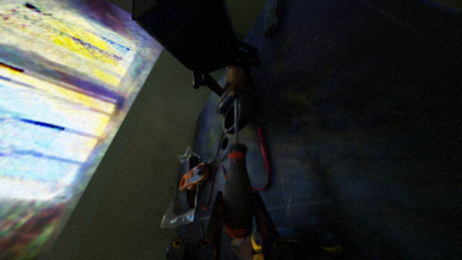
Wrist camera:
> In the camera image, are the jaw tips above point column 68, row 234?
Yes.
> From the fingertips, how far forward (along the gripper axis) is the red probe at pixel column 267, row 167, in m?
I'd say 0.049 metres.
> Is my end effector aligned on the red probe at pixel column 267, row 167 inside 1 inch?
no
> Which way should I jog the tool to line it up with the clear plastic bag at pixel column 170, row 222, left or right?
Pretty sure it's left.
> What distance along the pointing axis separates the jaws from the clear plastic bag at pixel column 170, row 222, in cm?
About 28.5 centimetres along the axis.
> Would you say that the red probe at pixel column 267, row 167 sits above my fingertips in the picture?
Yes.
